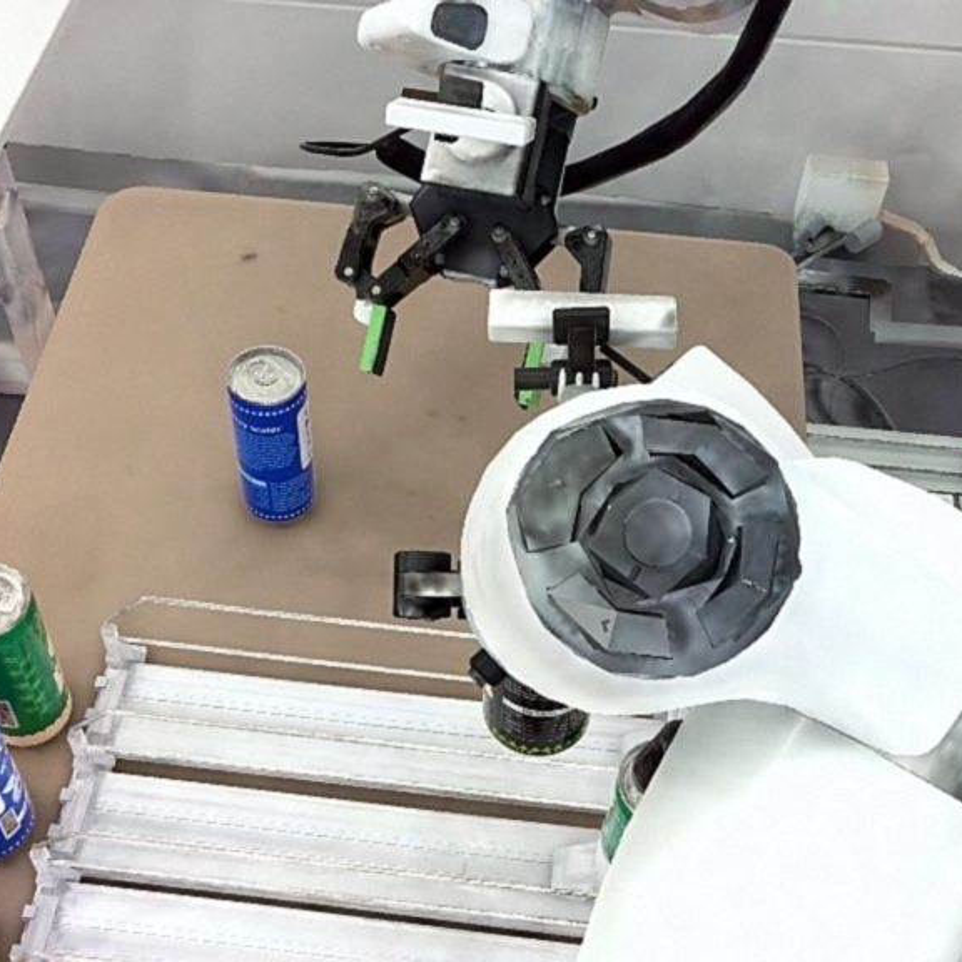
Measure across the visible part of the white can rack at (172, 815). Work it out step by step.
Actual size ≈ 33.1 cm
Edges: (71, 777), (604, 838)
Size in pixels = √((604 - 71)² + (838 - 777)²) = 536 px
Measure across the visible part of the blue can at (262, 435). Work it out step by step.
Actual size ≈ 5.1 cm
Edges: (234, 439), (310, 429)
Size in pixels = √((310 - 234)² + (439 - 429)²) = 77 px
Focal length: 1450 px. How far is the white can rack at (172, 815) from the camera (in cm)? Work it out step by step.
Depth = focal length × actual size / size in pixels = 1450 × 33.1 / 536 = 89.5 cm
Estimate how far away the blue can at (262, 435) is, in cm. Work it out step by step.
Depth = focal length × actual size / size in pixels = 1450 × 5.1 / 77 = 96.0 cm
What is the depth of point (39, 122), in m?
2.468
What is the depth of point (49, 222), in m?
2.532
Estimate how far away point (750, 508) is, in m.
0.345
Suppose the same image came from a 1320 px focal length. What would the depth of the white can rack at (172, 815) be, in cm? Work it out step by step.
Depth = focal length × actual size / size in pixels = 1320 × 33.1 / 536 = 81.5 cm
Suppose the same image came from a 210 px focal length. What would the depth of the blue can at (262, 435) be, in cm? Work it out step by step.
Depth = focal length × actual size / size in pixels = 210 × 5.1 / 77 = 13.9 cm
